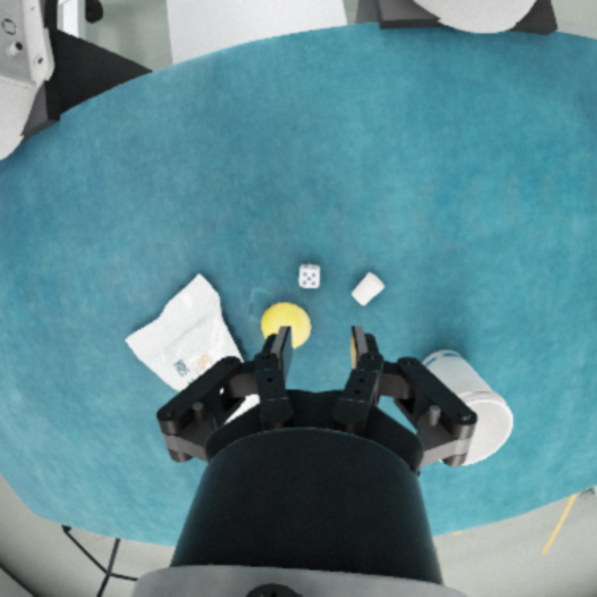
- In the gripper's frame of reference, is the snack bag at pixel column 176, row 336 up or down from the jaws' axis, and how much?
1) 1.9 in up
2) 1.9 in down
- 2
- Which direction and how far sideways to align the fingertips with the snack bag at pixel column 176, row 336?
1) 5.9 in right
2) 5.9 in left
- 2
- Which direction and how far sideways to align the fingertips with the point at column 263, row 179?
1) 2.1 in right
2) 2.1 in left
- 2
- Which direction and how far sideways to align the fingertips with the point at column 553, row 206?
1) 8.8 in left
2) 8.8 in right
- 2
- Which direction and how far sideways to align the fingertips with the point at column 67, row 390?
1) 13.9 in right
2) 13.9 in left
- 2
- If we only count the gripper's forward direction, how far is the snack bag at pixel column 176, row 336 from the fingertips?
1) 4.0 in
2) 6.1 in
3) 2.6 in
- 1
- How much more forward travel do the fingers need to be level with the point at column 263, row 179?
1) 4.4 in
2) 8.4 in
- 1
